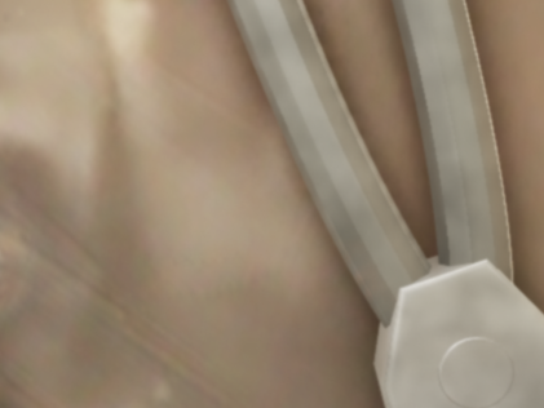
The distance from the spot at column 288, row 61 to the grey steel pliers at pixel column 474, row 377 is 48 mm.
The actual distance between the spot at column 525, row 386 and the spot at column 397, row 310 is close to 20 mm.
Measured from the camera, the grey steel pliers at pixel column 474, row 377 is 115 mm away.
